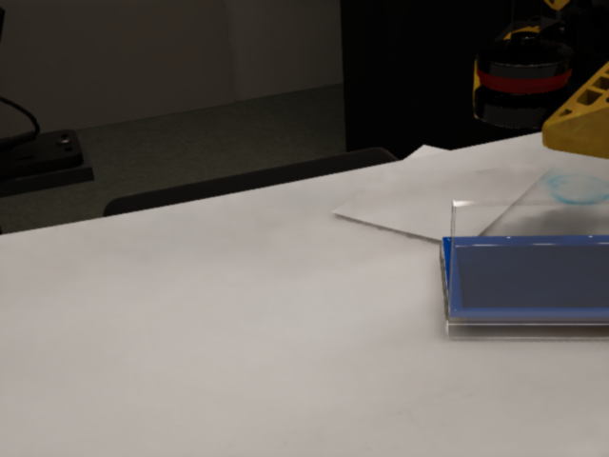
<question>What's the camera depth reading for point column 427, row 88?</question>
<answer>237.9 centimeters.</answer>
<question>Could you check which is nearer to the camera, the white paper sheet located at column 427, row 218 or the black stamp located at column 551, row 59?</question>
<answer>The black stamp.</answer>
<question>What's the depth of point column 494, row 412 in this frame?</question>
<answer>40.0 centimeters.</answer>
